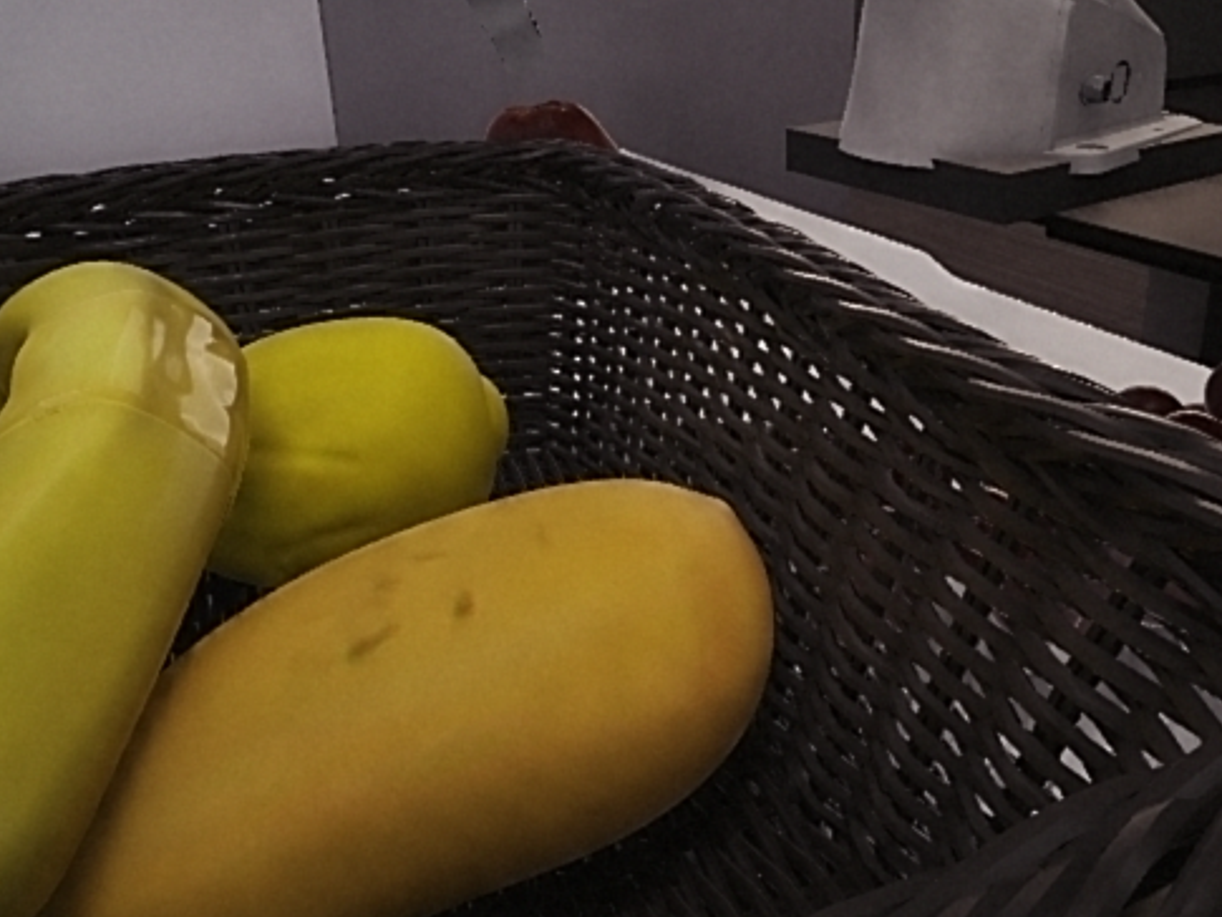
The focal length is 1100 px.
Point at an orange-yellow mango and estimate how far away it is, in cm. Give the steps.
Location: (595, 701)
Edges: (317, 569), (462, 901)
Span in pixels = √((462 - 317)² + (901 - 569)²) = 362 px
Real span ≈ 5.4 cm
Distance from the camera = focal length · real span / span in pixels = 1100 · 5.4 / 362 = 16.4 cm
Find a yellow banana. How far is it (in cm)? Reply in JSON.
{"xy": [56, 505], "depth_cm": 15.4}
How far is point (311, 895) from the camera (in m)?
0.146
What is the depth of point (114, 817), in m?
0.146
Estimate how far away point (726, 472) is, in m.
0.233
